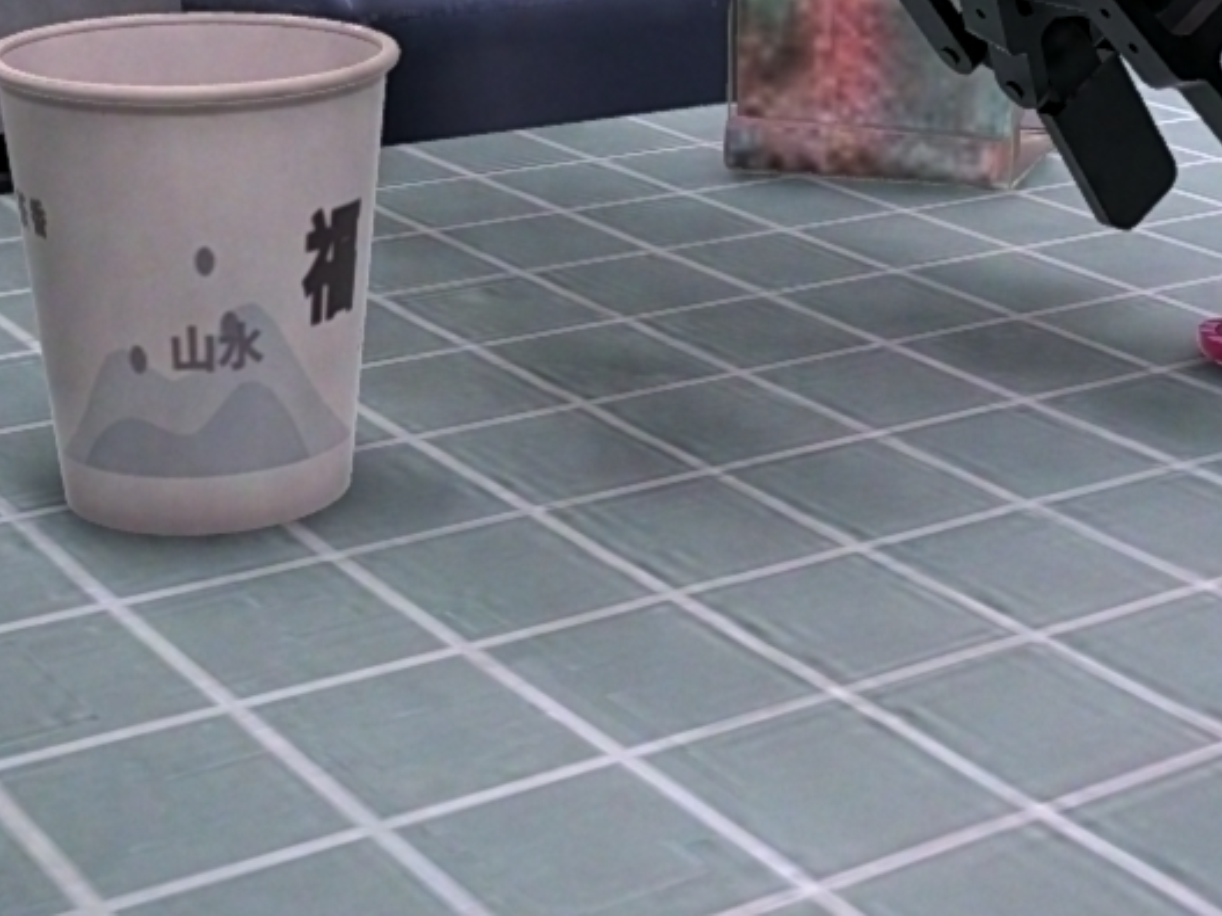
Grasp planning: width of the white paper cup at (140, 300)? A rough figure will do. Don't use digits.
six centimetres
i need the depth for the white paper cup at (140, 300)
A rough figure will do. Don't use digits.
forty-four centimetres
